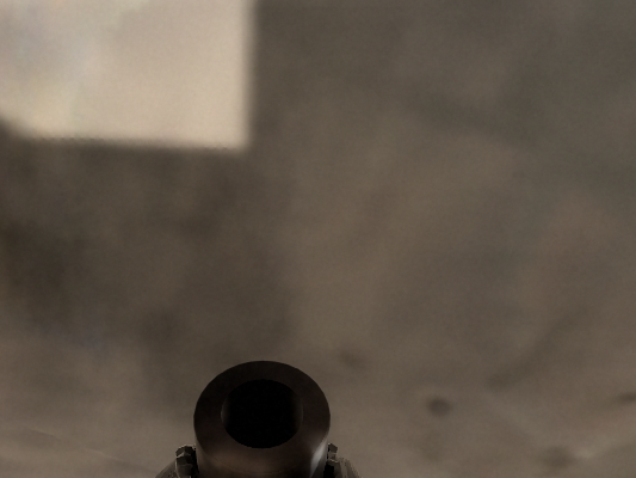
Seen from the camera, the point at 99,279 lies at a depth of 10 centimeters.
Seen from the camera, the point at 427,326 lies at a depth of 11 centimeters.
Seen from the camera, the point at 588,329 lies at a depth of 11 centimeters.
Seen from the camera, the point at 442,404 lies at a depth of 12 centimeters.
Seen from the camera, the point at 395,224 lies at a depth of 9 centimeters.
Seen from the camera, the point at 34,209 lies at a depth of 10 centimeters.
